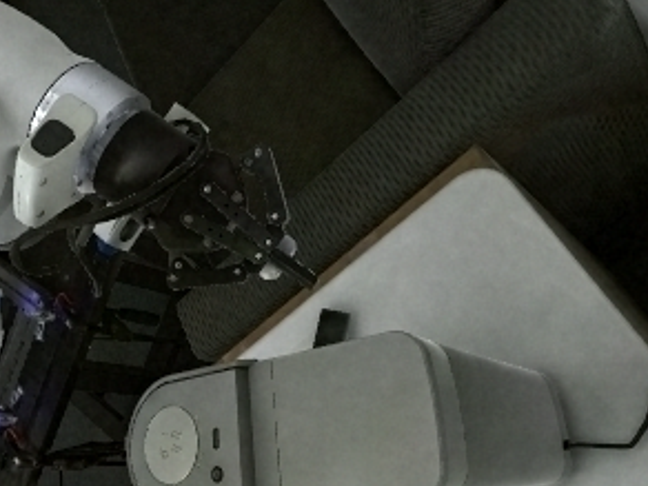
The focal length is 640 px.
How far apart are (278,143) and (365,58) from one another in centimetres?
22.3

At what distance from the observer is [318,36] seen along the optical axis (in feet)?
4.199

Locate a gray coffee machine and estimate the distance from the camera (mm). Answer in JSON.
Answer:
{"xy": [307, 427], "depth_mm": 443}

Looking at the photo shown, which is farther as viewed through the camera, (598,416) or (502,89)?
(502,89)

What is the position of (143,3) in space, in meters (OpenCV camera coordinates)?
(-0.483, -0.625, 1.664)

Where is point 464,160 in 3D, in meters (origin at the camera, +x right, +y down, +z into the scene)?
(0.166, -0.098, 0.811)

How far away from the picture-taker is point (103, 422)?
185.1cm

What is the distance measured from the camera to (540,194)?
1048 mm

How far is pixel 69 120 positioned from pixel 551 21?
2.008ft

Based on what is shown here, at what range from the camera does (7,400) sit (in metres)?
1.057

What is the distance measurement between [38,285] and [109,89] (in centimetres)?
76.0

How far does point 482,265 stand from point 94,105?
0.453 m

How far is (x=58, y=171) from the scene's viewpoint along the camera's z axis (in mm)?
413

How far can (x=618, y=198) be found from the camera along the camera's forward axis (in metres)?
1.187

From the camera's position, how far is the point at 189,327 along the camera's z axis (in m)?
1.031

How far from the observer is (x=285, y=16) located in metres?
1.353
